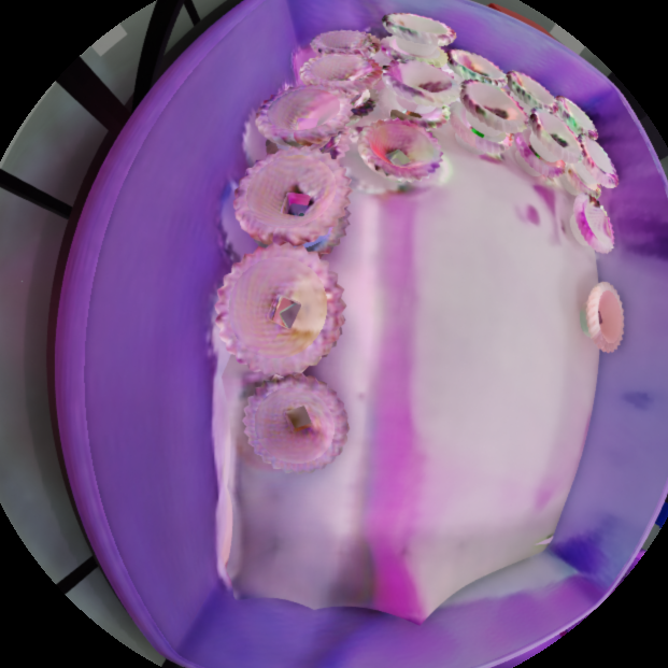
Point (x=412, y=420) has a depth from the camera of 16cm.
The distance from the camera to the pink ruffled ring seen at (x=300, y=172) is 12cm.
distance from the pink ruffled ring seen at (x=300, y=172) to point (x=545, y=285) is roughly 20cm
